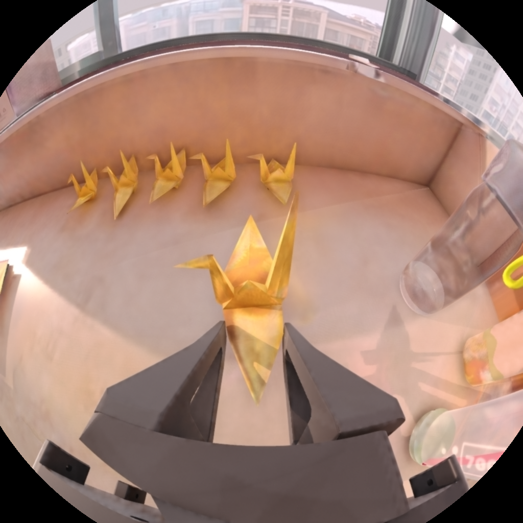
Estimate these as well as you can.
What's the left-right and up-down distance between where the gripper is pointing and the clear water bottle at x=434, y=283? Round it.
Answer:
Right 15 centimetres; up 1 centimetre.
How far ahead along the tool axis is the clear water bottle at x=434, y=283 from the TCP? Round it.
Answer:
Around 3 centimetres.
